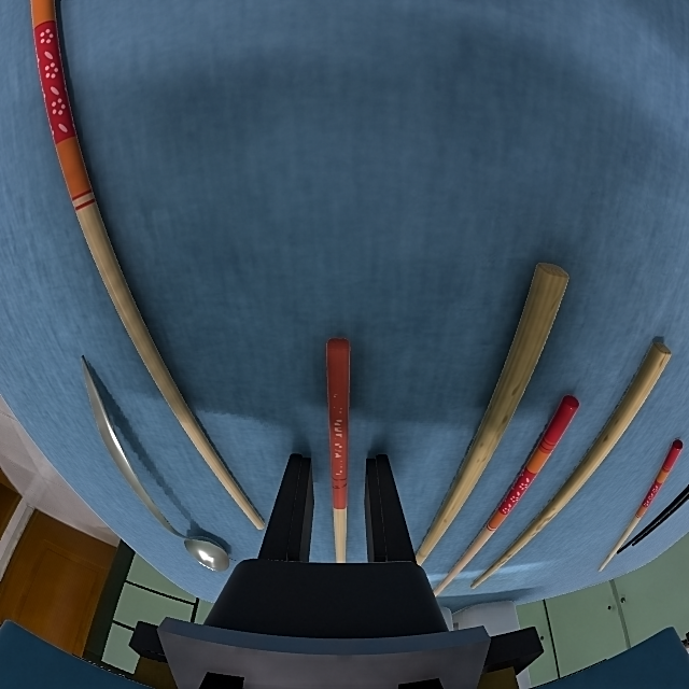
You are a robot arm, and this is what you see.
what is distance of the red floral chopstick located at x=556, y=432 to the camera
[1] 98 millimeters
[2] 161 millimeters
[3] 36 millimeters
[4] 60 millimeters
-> 1
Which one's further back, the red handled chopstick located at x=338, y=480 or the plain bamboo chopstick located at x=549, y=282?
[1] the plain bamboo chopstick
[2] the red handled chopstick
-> 2
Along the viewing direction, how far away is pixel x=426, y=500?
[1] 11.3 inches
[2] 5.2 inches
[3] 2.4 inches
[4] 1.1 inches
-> 2
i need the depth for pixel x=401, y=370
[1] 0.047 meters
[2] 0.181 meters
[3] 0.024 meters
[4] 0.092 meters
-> 4
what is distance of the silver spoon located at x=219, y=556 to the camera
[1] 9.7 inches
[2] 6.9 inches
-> 2
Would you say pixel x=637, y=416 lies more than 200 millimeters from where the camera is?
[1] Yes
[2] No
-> 2
